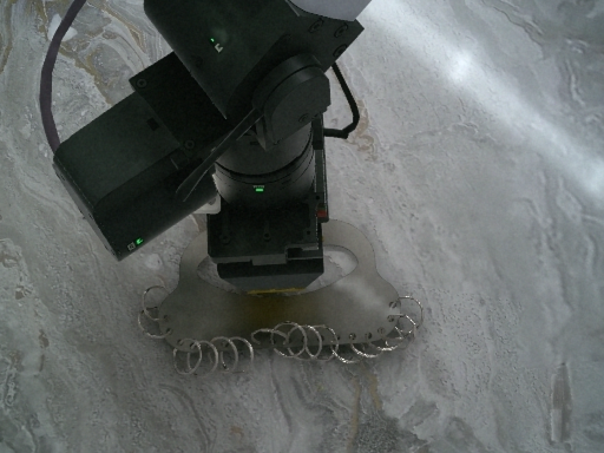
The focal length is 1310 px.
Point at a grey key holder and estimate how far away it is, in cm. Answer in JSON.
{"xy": [190, 300], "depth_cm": 79.7}
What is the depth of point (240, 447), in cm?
76.8
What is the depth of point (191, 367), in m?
0.787
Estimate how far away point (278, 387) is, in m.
0.781
